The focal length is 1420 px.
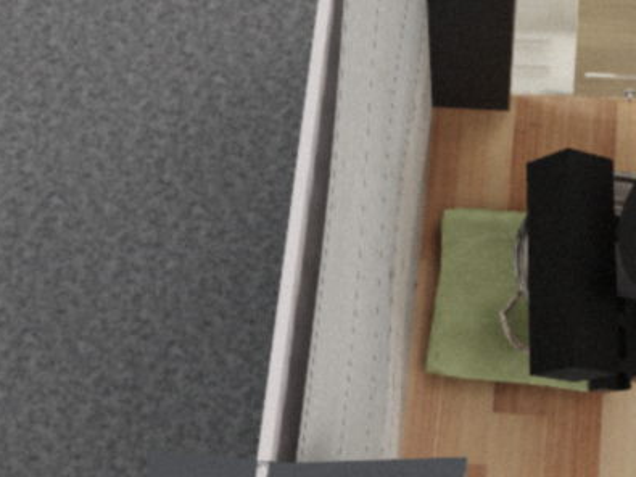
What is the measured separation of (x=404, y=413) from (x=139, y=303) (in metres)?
0.732

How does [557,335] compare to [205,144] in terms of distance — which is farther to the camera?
[205,144]

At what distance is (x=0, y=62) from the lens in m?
1.634

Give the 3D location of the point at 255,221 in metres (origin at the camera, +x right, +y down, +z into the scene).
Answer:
(-0.067, -0.018, 1.525)

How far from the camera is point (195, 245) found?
59.90 inches

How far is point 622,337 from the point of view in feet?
2.047

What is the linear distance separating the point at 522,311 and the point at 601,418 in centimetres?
7.4

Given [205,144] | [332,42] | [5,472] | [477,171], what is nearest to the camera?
[332,42]

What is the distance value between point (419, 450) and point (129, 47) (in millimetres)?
930

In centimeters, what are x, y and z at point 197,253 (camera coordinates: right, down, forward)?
(-12.9, 1.6, 151.8)

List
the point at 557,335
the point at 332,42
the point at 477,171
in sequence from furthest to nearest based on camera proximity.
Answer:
the point at 477,171 > the point at 557,335 > the point at 332,42

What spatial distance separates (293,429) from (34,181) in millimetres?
1190

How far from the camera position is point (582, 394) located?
2.641 feet

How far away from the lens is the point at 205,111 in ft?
5.192

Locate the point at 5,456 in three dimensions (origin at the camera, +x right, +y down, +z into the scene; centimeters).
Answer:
(-32.2, 22.5, 145.1)

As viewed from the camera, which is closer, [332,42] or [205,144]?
[332,42]

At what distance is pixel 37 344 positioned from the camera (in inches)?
58.88

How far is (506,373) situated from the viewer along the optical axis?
805mm

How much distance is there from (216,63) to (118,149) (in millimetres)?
148

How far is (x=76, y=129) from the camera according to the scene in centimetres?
159.0

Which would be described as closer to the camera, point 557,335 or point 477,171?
point 557,335

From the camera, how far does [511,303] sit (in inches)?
29.43

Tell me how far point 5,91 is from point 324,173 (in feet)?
4.023
